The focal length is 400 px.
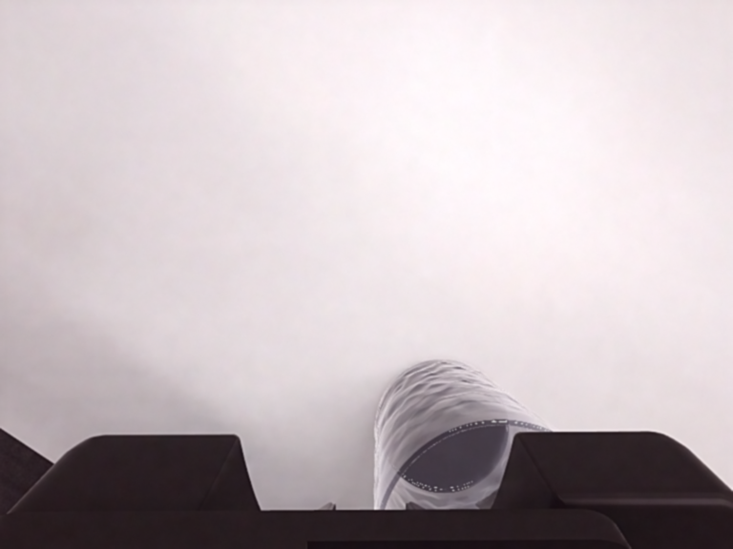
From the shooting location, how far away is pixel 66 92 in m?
0.223

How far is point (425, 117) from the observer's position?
220 millimetres

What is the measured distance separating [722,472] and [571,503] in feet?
0.868

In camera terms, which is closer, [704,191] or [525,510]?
[525,510]

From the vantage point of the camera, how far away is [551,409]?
0.219 metres

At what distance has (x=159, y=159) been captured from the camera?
0.728 ft

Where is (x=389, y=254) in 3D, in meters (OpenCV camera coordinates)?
(0.013, -0.011, 0.220)

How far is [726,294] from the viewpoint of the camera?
0.715 ft

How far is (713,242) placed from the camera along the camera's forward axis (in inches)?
8.59

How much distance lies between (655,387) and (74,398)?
322 millimetres

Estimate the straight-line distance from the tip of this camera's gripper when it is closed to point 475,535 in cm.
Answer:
12.6

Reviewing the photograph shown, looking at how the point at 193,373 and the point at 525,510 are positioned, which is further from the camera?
the point at 193,373

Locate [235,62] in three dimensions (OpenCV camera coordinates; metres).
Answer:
(-0.073, -0.119, 0.222)

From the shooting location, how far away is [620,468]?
0.042m

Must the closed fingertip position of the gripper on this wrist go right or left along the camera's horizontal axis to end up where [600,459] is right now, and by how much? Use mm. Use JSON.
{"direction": "right", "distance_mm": 24}

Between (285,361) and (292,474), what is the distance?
0.063 meters

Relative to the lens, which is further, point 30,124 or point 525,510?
point 30,124

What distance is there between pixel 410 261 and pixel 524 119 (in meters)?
0.101

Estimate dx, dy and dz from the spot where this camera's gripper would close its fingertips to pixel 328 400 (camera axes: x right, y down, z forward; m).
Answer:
(-0.022, -0.016, 0.078)

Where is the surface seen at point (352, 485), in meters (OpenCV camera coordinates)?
(-0.008, 0.117, 0.220)

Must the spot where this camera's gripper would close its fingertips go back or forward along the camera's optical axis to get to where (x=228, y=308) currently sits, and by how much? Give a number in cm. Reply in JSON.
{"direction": "forward", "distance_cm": 7.9}

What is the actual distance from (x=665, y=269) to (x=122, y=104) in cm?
31.5

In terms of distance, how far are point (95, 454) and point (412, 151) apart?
0.205m

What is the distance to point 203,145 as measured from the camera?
22.2 cm

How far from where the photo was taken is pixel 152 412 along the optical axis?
0.725 ft
